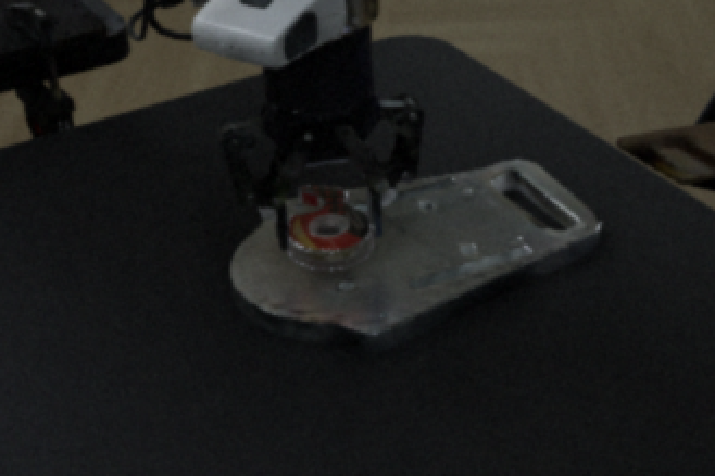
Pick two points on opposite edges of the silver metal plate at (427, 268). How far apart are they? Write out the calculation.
True span ≈ 29.2 cm
Edges: (239, 309), (595, 211)
Span in the image = √((595 − 239)² + (309 − 211)²) = 369 px
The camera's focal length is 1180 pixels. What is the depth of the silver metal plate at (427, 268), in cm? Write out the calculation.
Distance = focal length × true span ÷ span in the image = 1180 × 29.2 ÷ 369 = 93.4 cm
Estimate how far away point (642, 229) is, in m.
0.946
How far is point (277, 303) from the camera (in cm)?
84.7
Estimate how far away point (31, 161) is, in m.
1.058
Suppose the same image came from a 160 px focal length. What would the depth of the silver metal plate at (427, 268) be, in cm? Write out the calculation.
Distance = focal length × true span ÷ span in the image = 160 × 29.2 ÷ 369 = 12.7 cm
